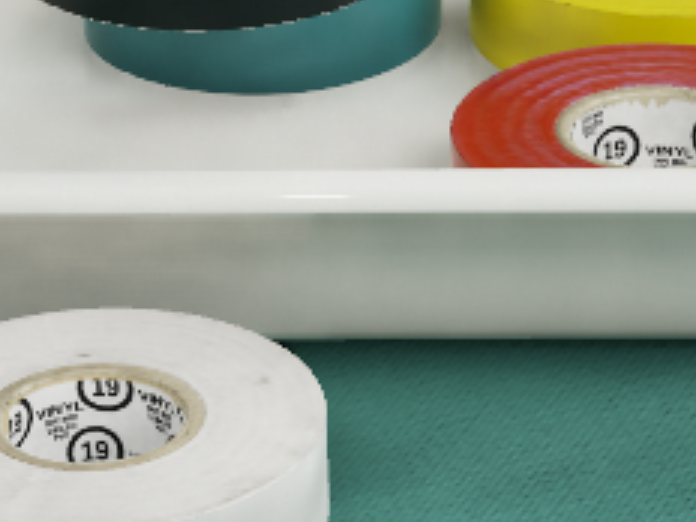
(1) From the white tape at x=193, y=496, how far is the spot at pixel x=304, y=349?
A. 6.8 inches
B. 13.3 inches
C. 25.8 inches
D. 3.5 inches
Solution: D.
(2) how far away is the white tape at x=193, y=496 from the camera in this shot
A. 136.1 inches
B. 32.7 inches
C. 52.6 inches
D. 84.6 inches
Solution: B.
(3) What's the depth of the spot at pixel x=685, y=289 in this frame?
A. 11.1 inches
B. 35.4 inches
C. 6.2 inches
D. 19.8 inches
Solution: B.
